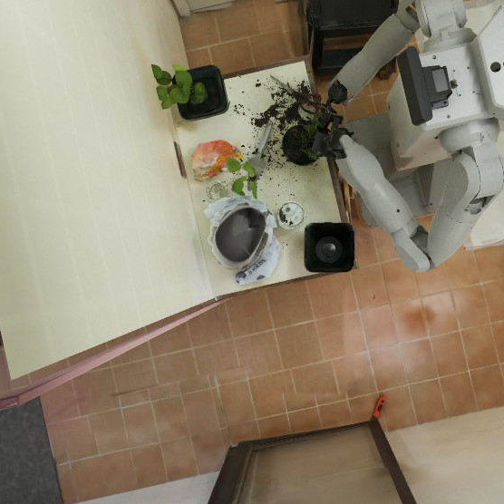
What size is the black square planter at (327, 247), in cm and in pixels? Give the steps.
Physical size ~ 17.0 cm
Opposite edges: (303, 247), (355, 247)
Size in pixels = 355 - 303 = 52 px
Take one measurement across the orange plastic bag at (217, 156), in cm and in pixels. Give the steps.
Physical size ~ 17.7 cm
Opposite edges: (191, 165), (239, 150)
Size in pixels = sqrt((239 - 191)**2 + (165 - 150)**2) = 50 px
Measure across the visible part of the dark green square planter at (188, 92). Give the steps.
Physical size ~ 23.4 cm
Opposite edges: (157, 92), (226, 92)
Size in pixels = 226 - 157 = 69 px
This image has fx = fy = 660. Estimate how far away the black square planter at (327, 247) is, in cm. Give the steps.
Depth = focal length * physical size / size in pixels = 660 * 17.0 / 52 = 215.8 cm
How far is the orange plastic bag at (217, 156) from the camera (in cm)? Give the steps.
Depth = focal length * physical size / size in pixels = 660 * 17.7 / 50 = 233.6 cm
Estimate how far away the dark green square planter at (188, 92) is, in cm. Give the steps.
Depth = focal length * physical size / size in pixels = 660 * 23.4 / 69 = 223.8 cm
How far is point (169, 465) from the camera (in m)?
3.273
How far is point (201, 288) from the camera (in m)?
2.124
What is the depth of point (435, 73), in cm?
152.3
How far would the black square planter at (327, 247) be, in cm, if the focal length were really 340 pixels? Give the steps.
Depth = focal length * physical size / size in pixels = 340 * 17.0 / 52 = 111.2 cm
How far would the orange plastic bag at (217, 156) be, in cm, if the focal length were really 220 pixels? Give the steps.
Depth = focal length * physical size / size in pixels = 220 * 17.7 / 50 = 77.9 cm
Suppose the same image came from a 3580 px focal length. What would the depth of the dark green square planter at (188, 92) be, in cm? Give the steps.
Depth = focal length * physical size / size in pixels = 3580 * 23.4 / 69 = 1214.1 cm
